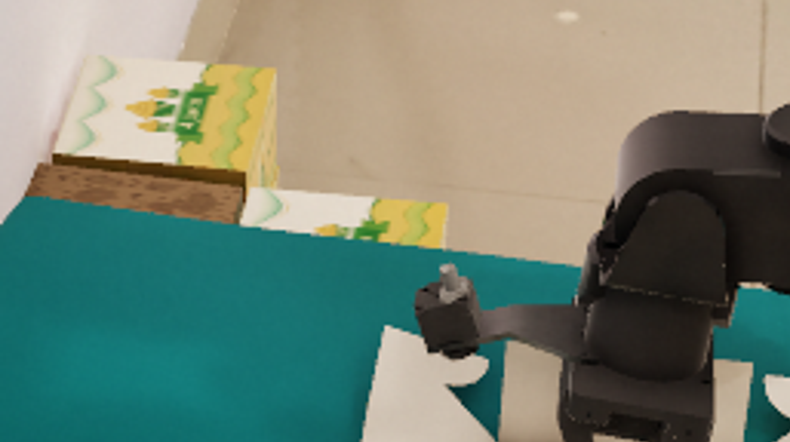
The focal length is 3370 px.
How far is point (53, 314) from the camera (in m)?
1.723
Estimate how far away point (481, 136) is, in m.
2.714
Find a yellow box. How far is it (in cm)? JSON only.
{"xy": [149, 130], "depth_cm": 205.5}
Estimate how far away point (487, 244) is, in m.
2.561
